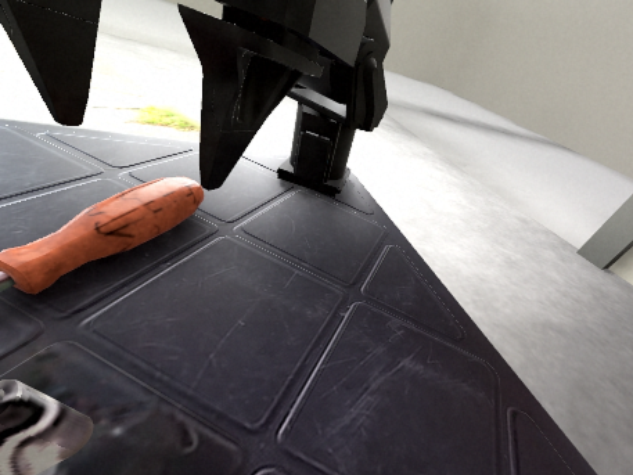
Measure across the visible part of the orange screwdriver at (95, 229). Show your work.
True size: about 2.8 cm
Edge pixels: (86, 207), (108, 256)
Size in the image = sqrt((108 - 86)^2 + (256 - 207)^2) = 54 px
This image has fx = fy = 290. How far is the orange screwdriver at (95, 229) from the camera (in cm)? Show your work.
Depth = focal length * true size / size in the image = 290 * 2.8 / 54 = 15.0 cm
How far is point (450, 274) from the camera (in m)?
1.518
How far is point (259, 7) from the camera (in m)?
0.084
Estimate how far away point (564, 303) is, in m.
1.565
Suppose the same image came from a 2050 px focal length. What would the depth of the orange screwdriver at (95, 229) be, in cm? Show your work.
Depth = focal length * true size / size in the image = 2050 * 2.8 / 54 = 106.3 cm
